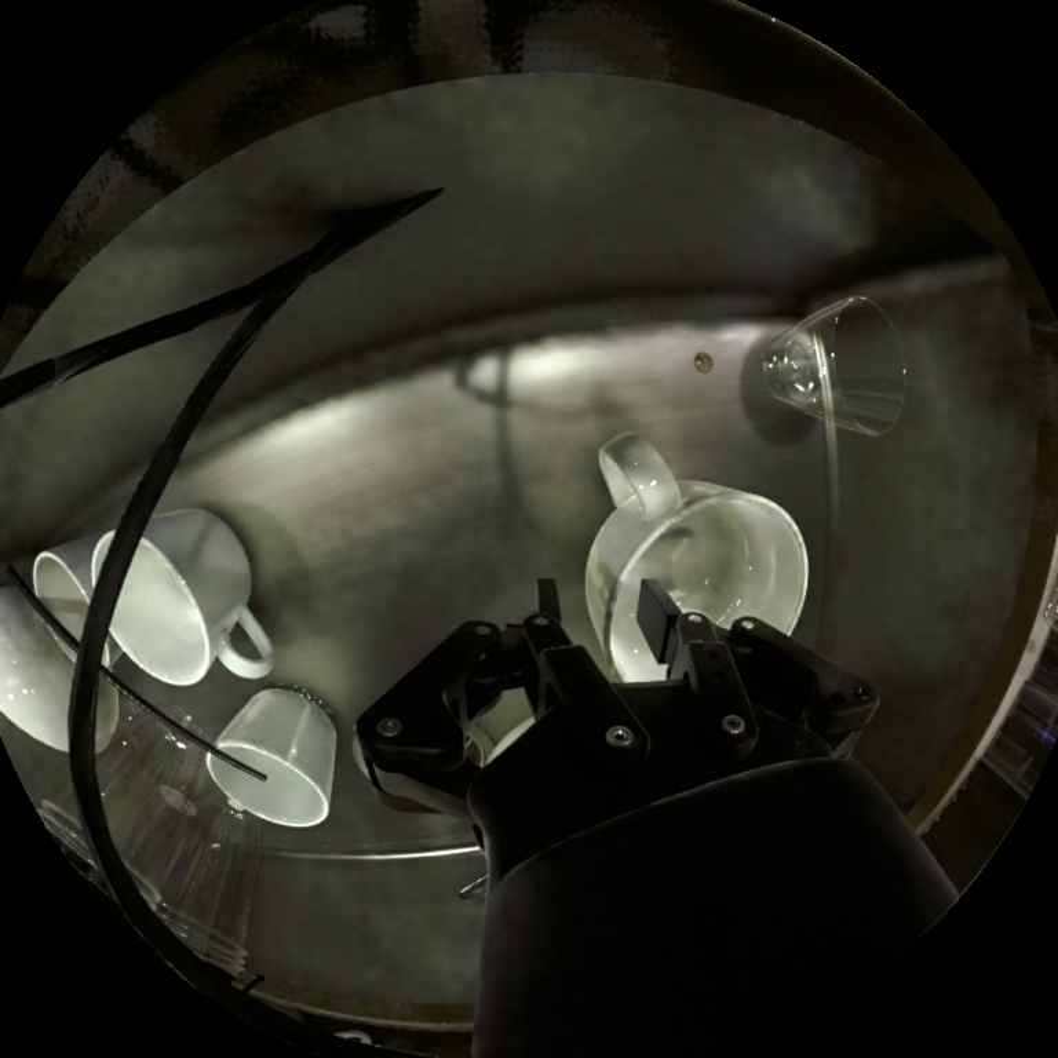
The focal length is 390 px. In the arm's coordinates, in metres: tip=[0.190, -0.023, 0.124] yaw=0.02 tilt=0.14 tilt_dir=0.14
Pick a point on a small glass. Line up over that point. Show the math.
Small glass: at (854, 390)
Going straight down, the gripper lands at: (566, 556)
Gap right in the image: about 0.173 m
Gap up in the image: about 0.118 m
Image right, in the arm's axes = (cos(yaw), sin(yaw)) = (cos(0.02), sin(0.02)) = (1.000, 0.020)
Image up, in the arm's axes = (-sin(yaw), cos(yaw)) = (-0.020, 1.000)
Move = gap right * image right + gap up * image up = 0.173 * (1.000, 0.020) + 0.118 * (-0.020, 1.000) = (0.171, 0.121) m
Goal = tip + move = (0.190, -0.023) + (0.171, 0.121) = (0.361, 0.098) m
Distance to move = sqrt(0.171^2 + 0.121^2) = 0.209 m
Lined up to begin with (within 0.02 m)? 0.209 >= 0.02, so no
